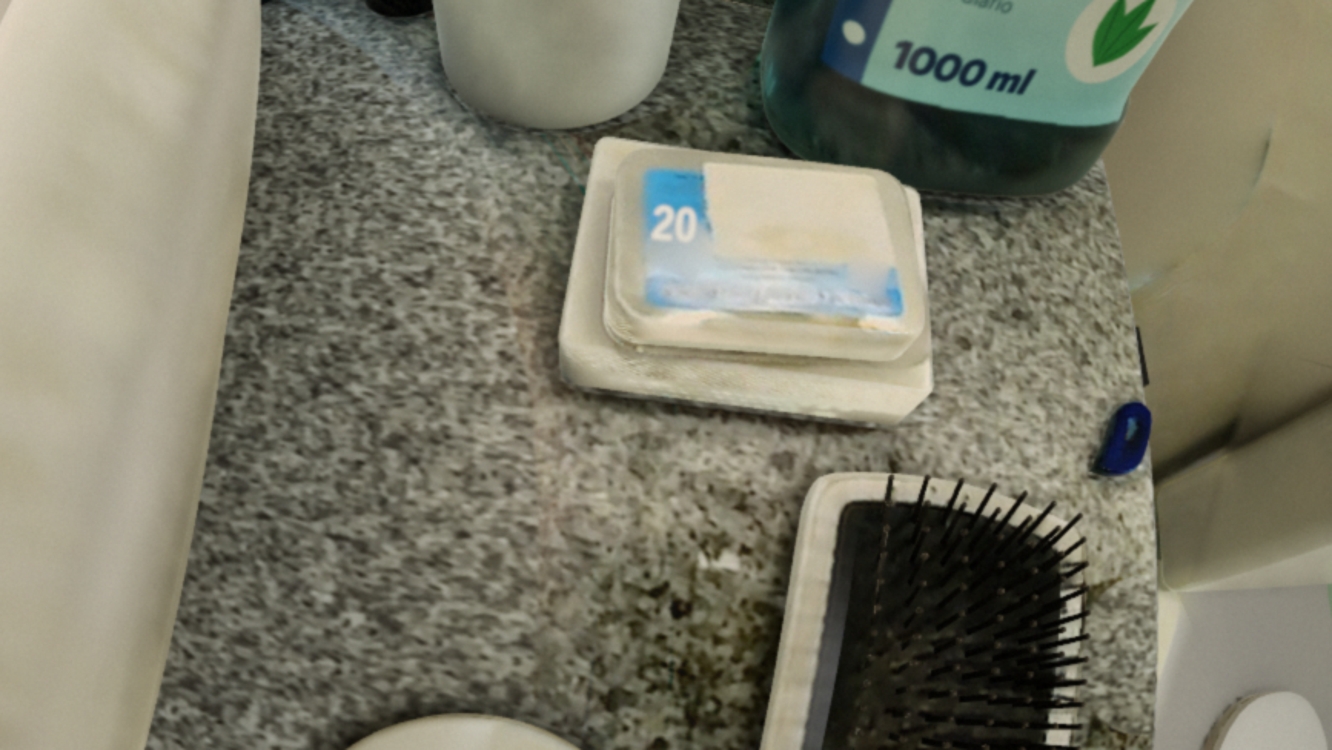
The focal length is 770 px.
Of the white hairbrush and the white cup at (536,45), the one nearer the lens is the white hairbrush.
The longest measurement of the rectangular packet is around seventy-seven millimetres.
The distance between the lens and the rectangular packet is one hundred eighty-one millimetres.
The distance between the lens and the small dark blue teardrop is two hundred three millimetres.
